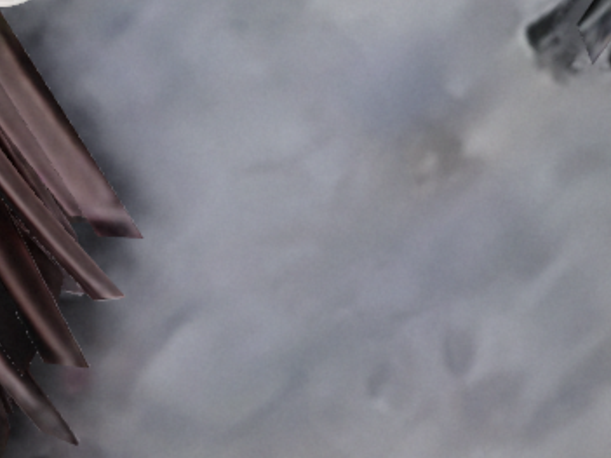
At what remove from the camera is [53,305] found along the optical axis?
0.202 meters

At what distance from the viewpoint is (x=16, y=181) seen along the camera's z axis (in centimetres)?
19.6

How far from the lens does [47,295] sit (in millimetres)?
201

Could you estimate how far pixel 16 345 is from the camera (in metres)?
0.204

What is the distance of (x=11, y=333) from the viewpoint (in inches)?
8.00
